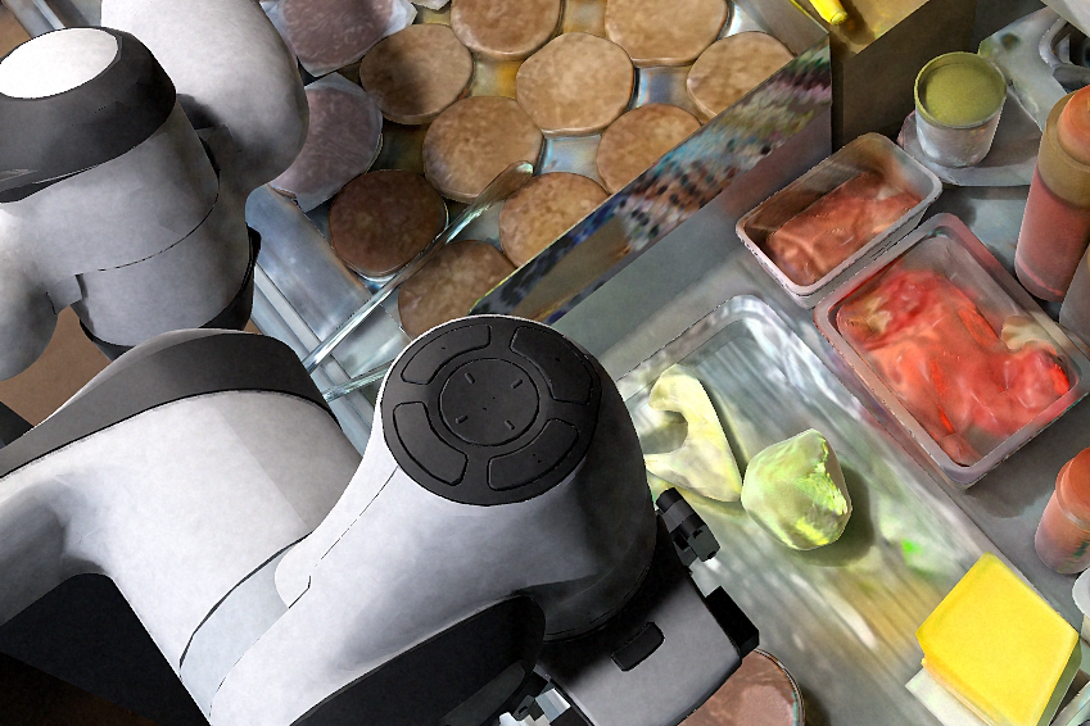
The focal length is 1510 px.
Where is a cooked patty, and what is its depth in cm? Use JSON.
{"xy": [575, 98], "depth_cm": 127.2}
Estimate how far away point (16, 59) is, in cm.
80.7
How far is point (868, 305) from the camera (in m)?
1.288
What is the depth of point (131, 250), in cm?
83.8
